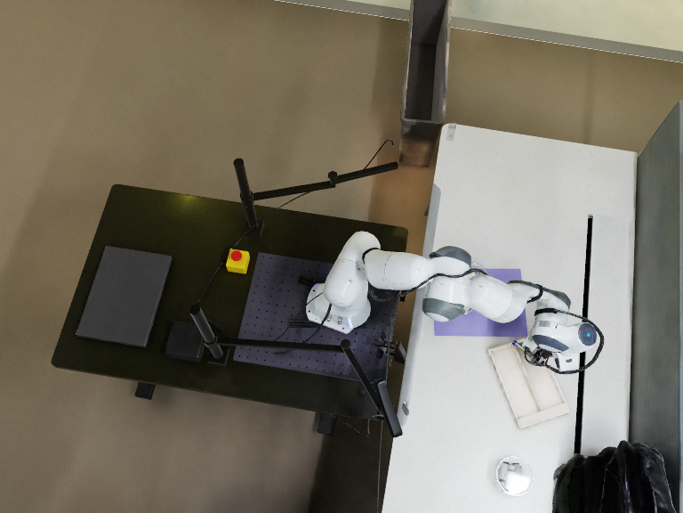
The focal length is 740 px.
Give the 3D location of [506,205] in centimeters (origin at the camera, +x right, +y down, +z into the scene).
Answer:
(63.0, -19.5, 283.5)

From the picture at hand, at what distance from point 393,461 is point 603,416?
73.0 cm

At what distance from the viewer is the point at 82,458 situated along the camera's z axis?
3151 mm

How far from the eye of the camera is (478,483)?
2420 millimetres

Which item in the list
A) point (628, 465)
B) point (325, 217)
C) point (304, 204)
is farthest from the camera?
point (304, 204)

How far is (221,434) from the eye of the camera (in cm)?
319.4

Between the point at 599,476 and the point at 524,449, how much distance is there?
0.970ft

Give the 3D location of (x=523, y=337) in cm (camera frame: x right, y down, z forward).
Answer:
(64.2, 28.7, 262.1)

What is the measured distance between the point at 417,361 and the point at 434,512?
0.501 metres

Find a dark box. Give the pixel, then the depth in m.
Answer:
[182,342], 2.533 m

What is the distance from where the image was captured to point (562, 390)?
254.5cm

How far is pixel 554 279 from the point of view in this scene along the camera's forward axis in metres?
2.712

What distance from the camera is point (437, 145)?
149.10 inches

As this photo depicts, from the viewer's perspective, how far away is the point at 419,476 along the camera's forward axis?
2.428m

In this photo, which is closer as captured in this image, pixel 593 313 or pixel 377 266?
pixel 377 266

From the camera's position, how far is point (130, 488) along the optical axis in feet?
10.177

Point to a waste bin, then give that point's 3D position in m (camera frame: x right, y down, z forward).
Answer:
(433, 79), at (0.489, -0.937, 3.938)

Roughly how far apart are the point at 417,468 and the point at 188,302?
3.214ft

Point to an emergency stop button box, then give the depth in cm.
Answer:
(235, 260), 263.4 cm

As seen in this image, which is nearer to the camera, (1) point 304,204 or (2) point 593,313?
(2) point 593,313

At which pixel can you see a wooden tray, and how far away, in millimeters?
(532, 405), 2521 millimeters
